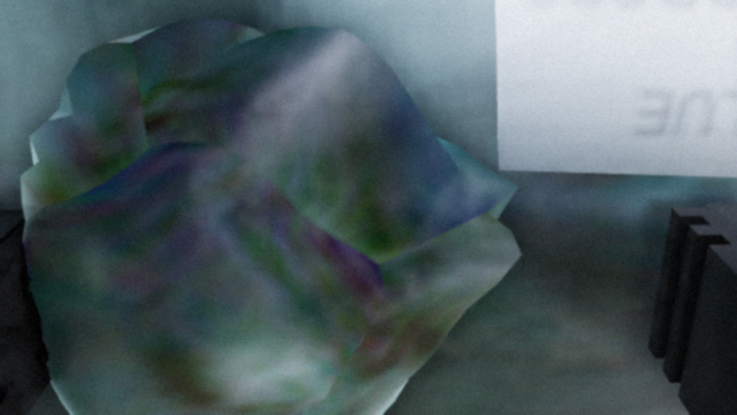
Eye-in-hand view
What's the depth to the spot at pixel (194, 96)? Answer in cm. Leave out the unit.
6.2
How far into the scene is the spot at pixel (392, 110), counting from the camera? Answer in cm. Leave out the unit.
6.5
How much distance separates the camera from the spot at pixel (379, 392)? Answer in cm. Leave out the unit.
7.7
What is the depth value of the spot at pixel (472, 182)? Answer in cm. Leave out the unit.
6.9
What's the depth of the spot at pixel (195, 158) in this frame? Answer in cm. Leave out the unit.
6.2
depth from camera for the spot at pixel (348, 198)
Answer in cm. Leave out the unit.
6.6
how far is the spot at pixel (194, 96) from the spot at pixel (195, 158) in real life
Answer in cm. Leave out the unit.
0.6
What's the distance from my viewpoint to the spot at pixel (325, 409)? Answer in cm. Leave out the unit.
7.5
